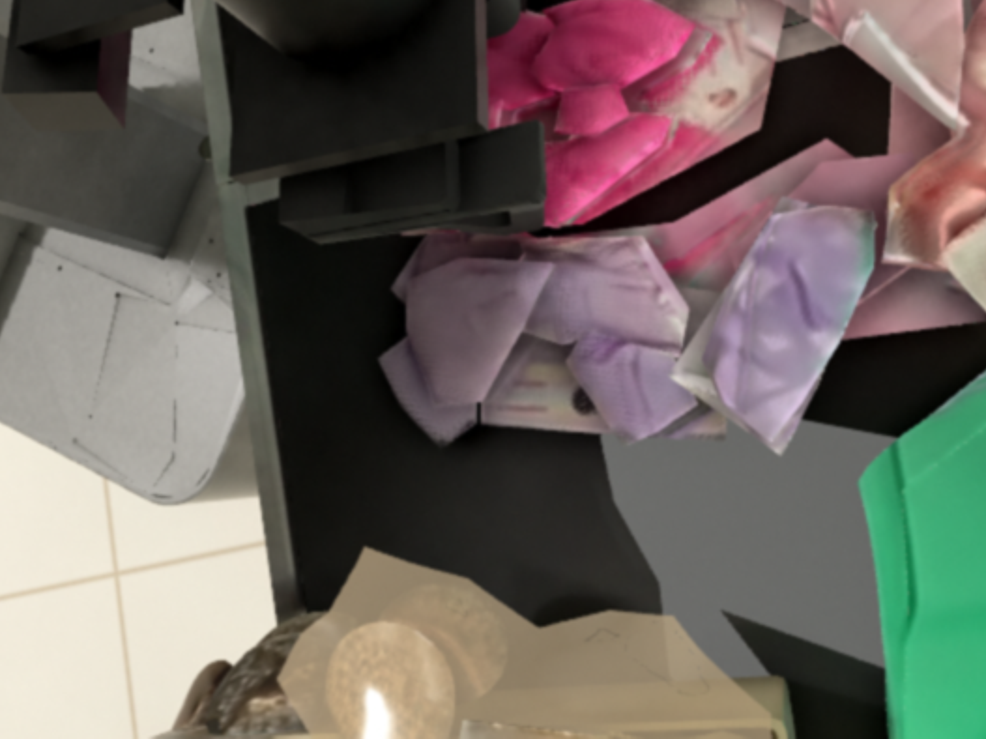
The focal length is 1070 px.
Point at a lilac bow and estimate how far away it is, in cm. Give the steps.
Position in the image: (783, 300)
Opposite edges: (724, 415), (857, 207)
Span in pixels = sqrt((857 - 724)^2 + (415 - 207)^2) = 247 px
True span: about 6.7 cm
Distance from the camera = focal length * true span / span in pixels = 1070 * 6.7 / 247 = 29.0 cm
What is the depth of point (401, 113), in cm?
23.8
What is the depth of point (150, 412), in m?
0.901
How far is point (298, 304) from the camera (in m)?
0.373
